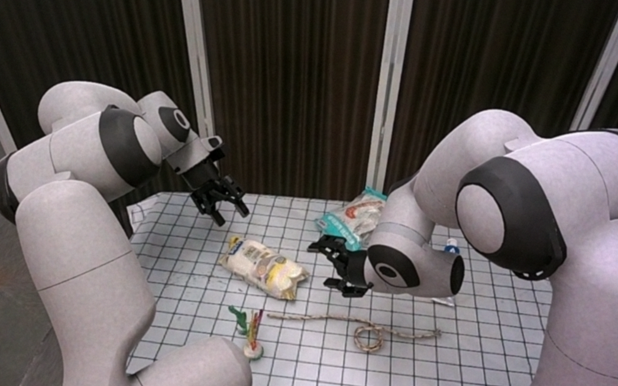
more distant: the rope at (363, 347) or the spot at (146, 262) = The spot at (146, 262).
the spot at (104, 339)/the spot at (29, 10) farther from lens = The spot at (29, 10).
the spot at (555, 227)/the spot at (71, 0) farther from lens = The spot at (71, 0).
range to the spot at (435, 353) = 107.5 cm.
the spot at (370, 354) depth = 107.1 cm.
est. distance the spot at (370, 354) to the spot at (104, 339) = 64.6 cm.
